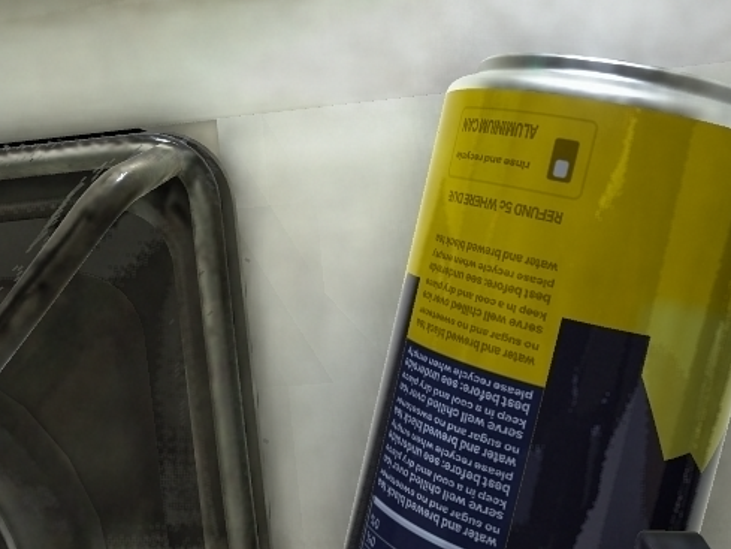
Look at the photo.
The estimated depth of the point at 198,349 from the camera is 7.3 inches.
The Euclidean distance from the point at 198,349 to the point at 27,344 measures 2.1 inches.
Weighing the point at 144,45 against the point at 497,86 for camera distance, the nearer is the point at 497,86.
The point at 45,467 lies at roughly 8.3 inches from the camera.
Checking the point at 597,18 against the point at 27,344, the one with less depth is the point at 597,18.
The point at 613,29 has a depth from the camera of 7.0 inches.
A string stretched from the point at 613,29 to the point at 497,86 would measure 2.4 inches.
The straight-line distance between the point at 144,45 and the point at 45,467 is 4.2 inches.
